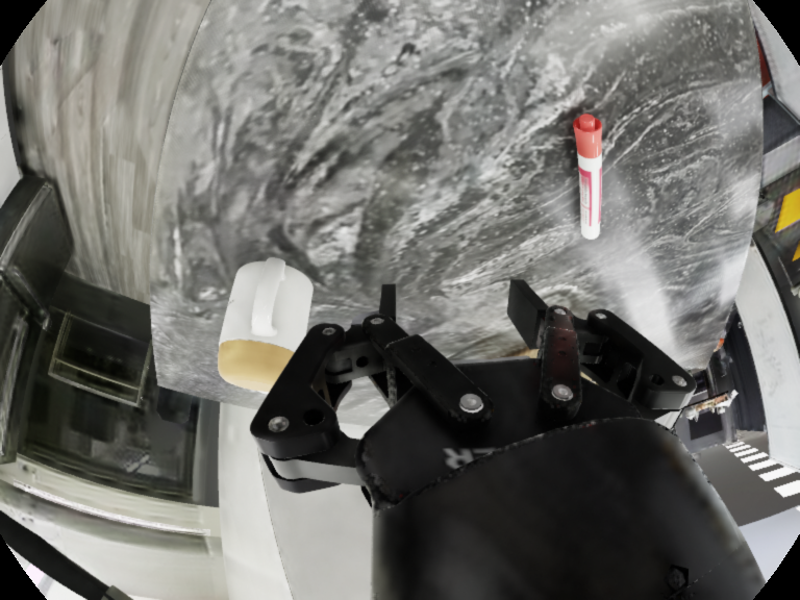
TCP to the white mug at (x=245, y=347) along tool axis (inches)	2.2
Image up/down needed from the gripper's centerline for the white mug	down
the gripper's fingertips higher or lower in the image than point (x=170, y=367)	higher
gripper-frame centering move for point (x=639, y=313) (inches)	right 14.0 / down 4.9
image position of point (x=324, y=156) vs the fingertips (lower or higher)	higher
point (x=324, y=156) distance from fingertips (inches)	4.8
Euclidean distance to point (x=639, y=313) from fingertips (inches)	16.7
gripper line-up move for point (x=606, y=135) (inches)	right 4.4 / up 4.0
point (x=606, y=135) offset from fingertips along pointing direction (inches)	1.4
